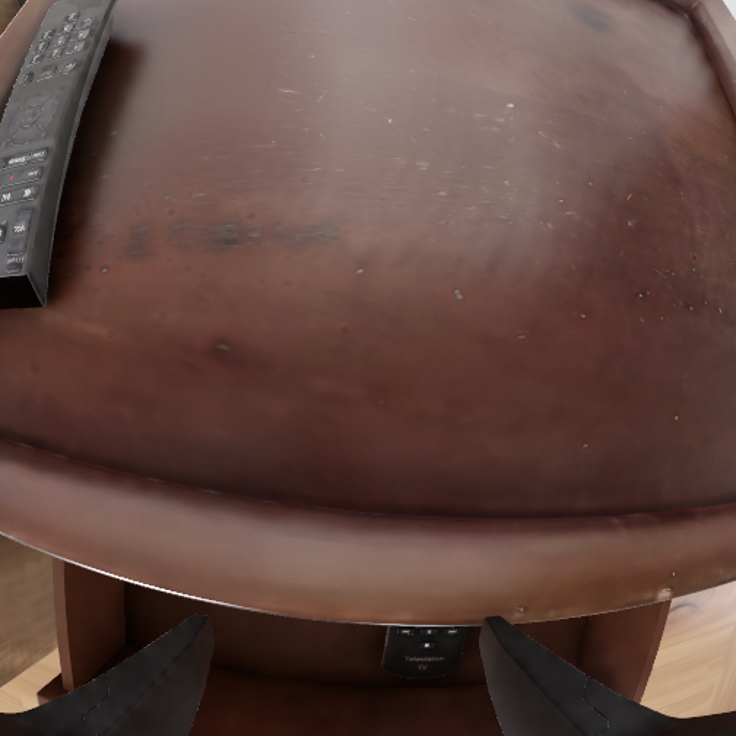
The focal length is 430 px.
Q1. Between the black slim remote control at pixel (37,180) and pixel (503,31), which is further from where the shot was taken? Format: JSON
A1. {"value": "pixel (503,31)"}

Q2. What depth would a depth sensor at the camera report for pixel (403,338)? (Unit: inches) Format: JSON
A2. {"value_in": 6.0}

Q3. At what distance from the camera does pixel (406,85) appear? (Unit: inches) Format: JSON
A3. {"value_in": 6.5}

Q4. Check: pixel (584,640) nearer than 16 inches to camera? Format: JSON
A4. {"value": true}

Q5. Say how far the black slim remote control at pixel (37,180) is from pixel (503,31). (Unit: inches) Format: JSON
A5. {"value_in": 9.5}

